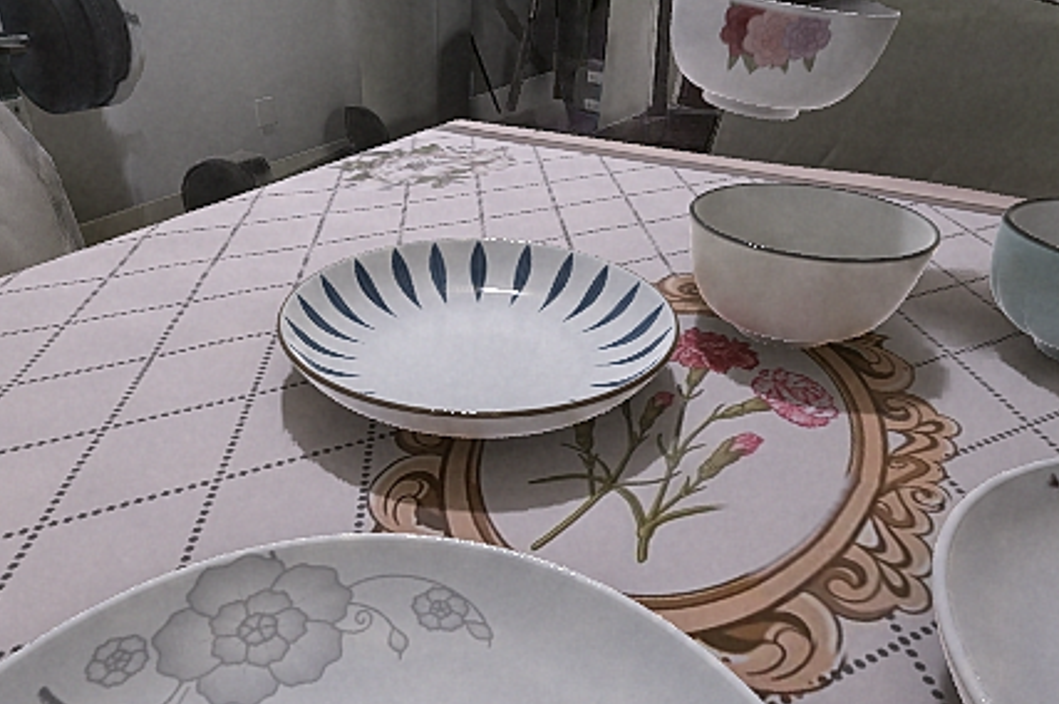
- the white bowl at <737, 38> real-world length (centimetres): 10.3
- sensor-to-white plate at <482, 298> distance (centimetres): 42.0
